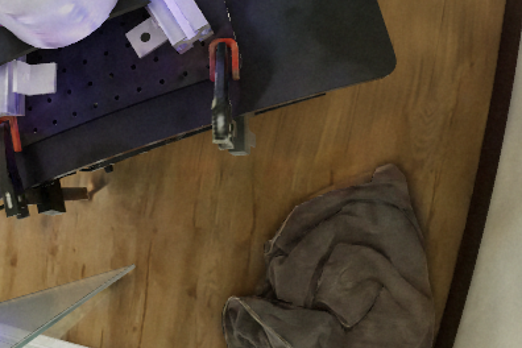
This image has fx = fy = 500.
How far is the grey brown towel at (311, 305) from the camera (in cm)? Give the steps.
True size ≈ 55.2 cm
Endpoints: (221, 320), (429, 286)
Size in pixels = √((429 − 221)² + (320 − 286)²) = 211 px
Depth = focal length × true size ÷ size in pixels = 500 × 55.2 ÷ 211 = 130.8 cm
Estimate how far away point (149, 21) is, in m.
0.466
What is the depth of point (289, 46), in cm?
49.3
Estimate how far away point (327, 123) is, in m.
1.234
